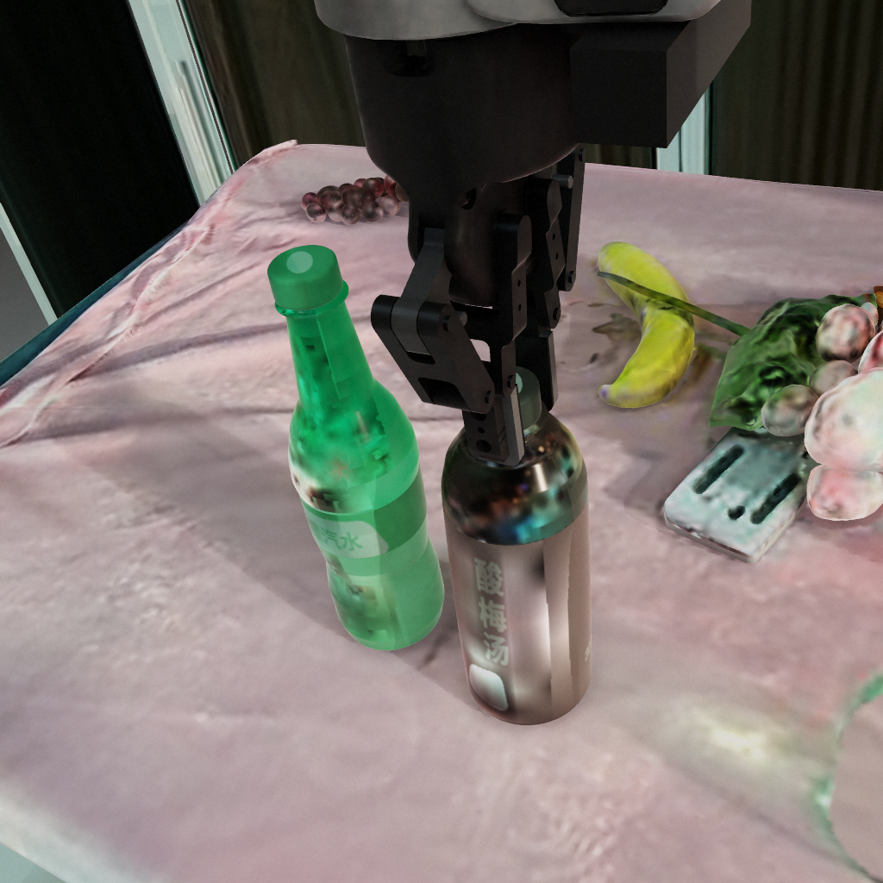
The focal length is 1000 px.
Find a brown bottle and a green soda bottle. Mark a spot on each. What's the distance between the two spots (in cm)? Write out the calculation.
Brown bottle: at (523, 615), depth ≈ 44.1 cm
Green soda bottle: at (357, 512), depth ≈ 47.2 cm
Gap in the image plane ≈ 8.7 cm
Depth gap = 47.2 - 44.1 = 3.1 cm
Distance = sqrt(gap in the image plane^2 + depth gap^2) = sqrt(8.7^2 + 3.1^2) = 9.2 cm
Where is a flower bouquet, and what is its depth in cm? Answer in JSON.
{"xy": [783, 366], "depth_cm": 61.1}
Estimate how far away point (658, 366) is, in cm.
65.2
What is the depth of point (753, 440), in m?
0.608
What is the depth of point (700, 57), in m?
0.272
